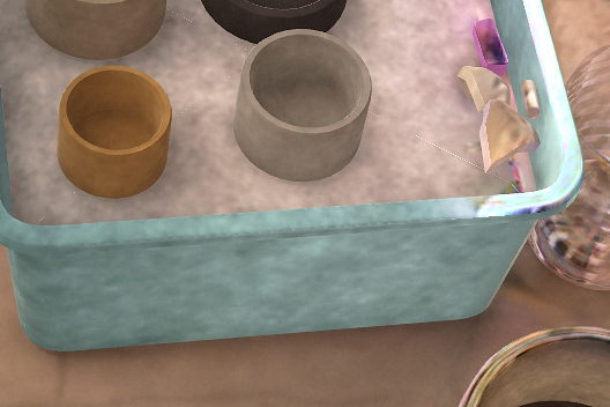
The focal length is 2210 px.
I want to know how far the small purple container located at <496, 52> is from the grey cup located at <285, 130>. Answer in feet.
0.5 ft
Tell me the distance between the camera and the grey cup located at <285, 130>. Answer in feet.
3.9 ft
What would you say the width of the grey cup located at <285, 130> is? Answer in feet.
0.2 ft
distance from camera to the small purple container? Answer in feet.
4.2 ft
